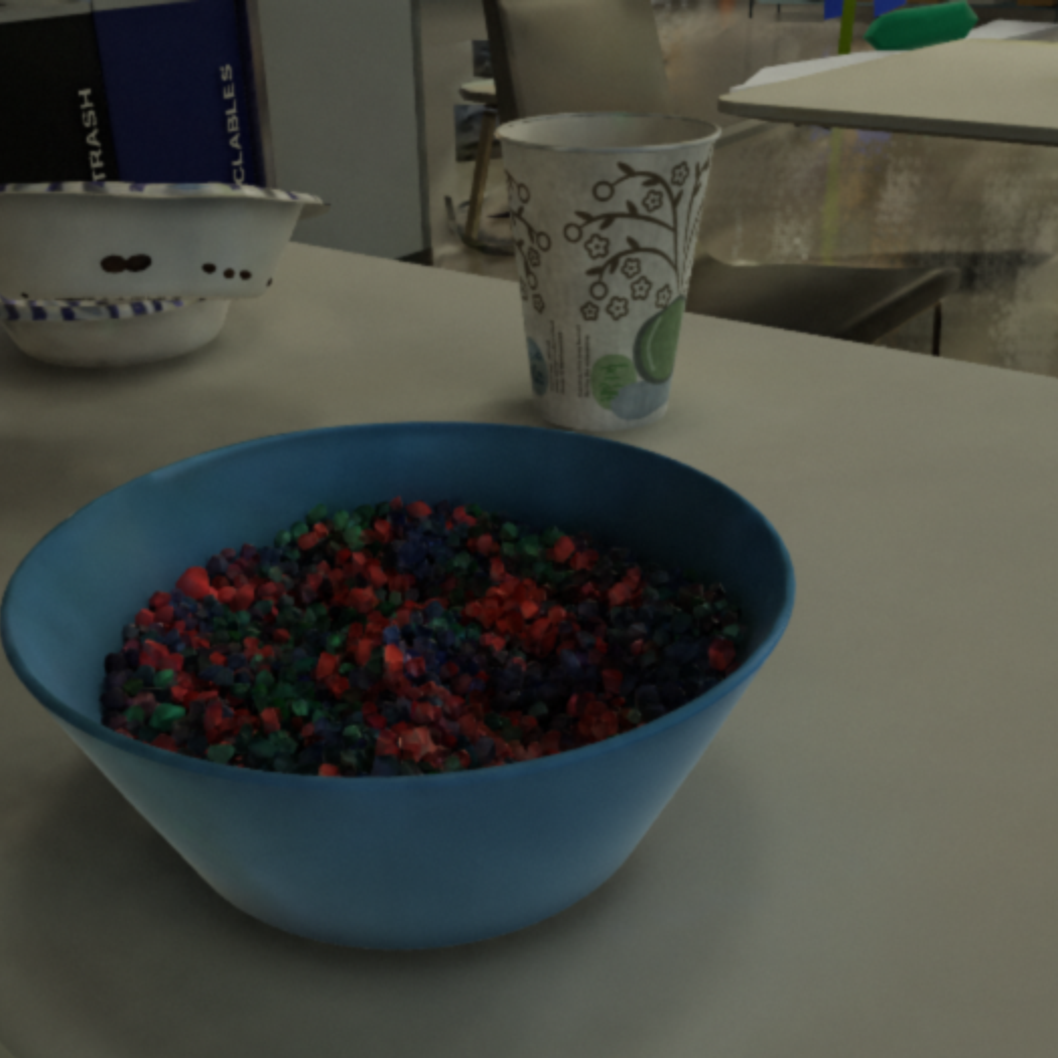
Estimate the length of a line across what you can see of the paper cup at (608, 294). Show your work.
True size ≈ 13.6 cm
Edge pixels: (608, 112), (608, 430)
Size in the image = 430 - 112 = 318 px
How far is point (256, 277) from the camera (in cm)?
49.0
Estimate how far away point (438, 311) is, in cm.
70.4
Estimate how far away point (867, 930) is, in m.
0.29
